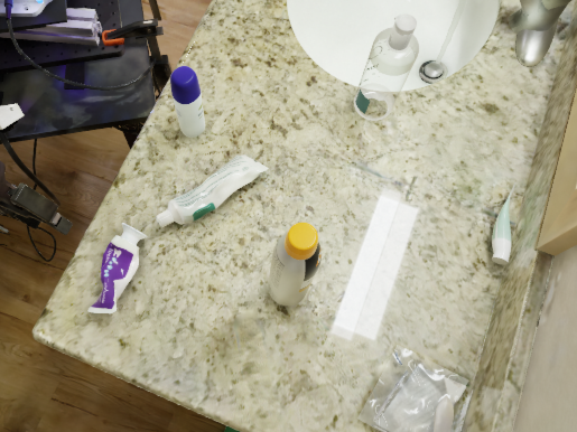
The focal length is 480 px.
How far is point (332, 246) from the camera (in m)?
0.653
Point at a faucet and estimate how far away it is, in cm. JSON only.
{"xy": [533, 17], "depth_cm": 72.3}
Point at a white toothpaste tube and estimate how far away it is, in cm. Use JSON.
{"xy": [202, 196], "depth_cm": 64.5}
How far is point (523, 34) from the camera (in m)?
0.741
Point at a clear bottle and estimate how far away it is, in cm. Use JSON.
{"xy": [381, 73], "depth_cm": 61.4}
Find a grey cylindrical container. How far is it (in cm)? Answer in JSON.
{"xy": [294, 285], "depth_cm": 52.6}
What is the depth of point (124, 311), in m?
0.628
